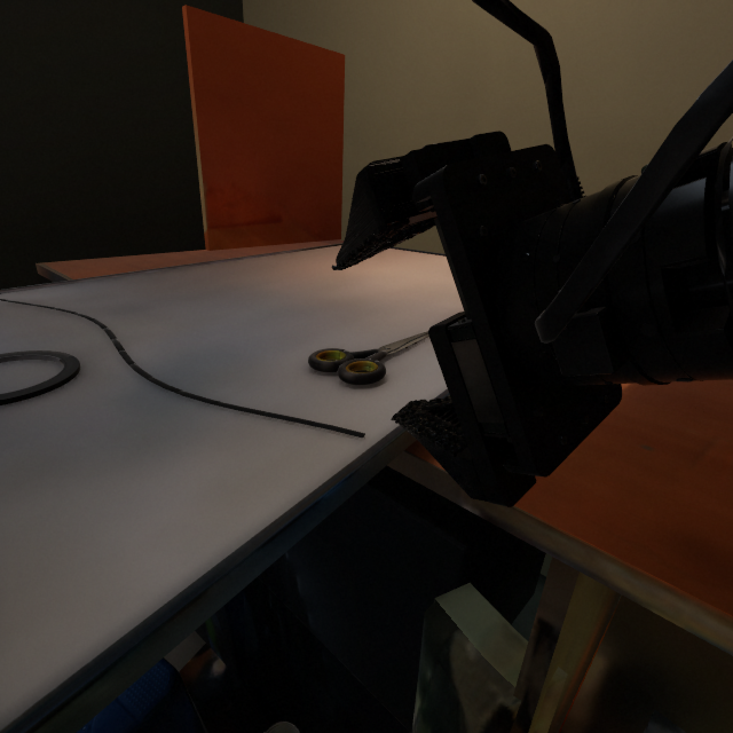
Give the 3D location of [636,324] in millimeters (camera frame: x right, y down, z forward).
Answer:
(64, -10, 104)

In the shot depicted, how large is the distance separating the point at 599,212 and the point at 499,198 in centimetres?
3.6

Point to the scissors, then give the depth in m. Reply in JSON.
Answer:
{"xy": [376, 367], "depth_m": 0.361}

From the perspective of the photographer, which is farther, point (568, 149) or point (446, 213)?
point (568, 149)

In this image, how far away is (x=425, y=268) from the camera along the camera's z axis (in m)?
0.824

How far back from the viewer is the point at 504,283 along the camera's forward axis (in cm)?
13.0

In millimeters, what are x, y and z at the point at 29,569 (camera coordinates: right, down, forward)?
(-136, 82, 177)

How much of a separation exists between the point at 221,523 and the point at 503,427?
0.454ft

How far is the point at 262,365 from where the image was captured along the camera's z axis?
1.229ft

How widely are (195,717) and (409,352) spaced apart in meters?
0.892

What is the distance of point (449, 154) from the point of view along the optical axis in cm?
15.5

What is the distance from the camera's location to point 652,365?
0.361 ft

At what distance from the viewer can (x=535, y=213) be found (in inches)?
5.88

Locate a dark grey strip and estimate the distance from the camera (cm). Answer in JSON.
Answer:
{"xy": [163, 385], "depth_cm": 32.8}

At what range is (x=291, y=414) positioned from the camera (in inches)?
11.86

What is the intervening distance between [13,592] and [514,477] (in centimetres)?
19.4

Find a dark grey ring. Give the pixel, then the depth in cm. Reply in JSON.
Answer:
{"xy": [69, 375], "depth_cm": 33.2}

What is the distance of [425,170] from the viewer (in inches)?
5.79

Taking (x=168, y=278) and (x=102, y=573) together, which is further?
(x=168, y=278)

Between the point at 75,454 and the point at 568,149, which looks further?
the point at 75,454
